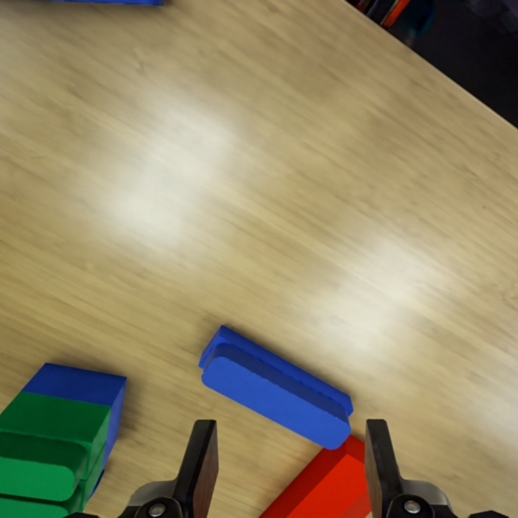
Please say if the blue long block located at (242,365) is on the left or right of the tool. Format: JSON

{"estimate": "left"}

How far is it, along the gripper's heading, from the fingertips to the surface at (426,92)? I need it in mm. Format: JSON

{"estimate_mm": 185}

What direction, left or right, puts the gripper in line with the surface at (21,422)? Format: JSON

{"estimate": "left"}

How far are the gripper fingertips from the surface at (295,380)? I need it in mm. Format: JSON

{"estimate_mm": 188}

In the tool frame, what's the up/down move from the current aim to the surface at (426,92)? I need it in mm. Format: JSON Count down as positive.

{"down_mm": -139}

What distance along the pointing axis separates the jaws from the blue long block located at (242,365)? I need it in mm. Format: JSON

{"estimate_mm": 150}

